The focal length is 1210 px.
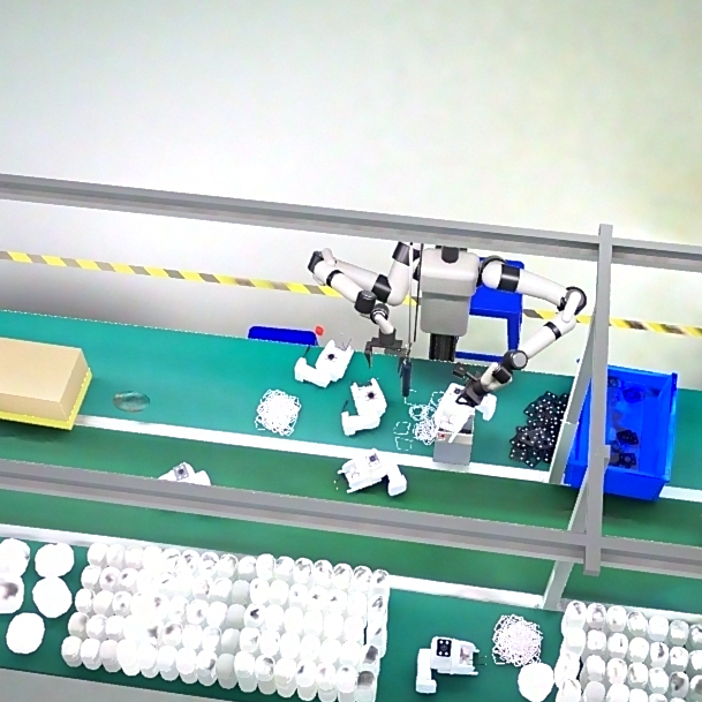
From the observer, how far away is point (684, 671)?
12.340 ft

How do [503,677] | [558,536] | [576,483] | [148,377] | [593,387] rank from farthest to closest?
[148,377] → [576,483] → [503,677] → [593,387] → [558,536]

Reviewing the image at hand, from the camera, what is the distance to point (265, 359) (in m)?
4.412

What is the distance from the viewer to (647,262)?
3.373 m

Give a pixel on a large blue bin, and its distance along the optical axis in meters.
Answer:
(653, 416), 4.251 meters

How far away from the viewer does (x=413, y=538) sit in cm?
293.7

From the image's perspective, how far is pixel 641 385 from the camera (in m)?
4.205

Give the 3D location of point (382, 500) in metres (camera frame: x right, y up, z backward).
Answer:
(0.106, -0.509, -4.096)

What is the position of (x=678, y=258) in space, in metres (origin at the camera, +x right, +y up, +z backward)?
(0.915, 0.258, -3.372)

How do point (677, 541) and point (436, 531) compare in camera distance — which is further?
point (677, 541)

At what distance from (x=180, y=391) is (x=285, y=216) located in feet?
3.636

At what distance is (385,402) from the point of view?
4.303 m

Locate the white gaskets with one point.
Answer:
(272,405)

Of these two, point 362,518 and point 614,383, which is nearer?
point 362,518

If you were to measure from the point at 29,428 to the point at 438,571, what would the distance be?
1.527 metres

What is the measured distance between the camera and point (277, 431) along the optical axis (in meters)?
4.246

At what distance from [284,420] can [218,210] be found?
1.017 m

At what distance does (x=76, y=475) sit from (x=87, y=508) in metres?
1.141

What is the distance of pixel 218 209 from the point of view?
3487 millimetres
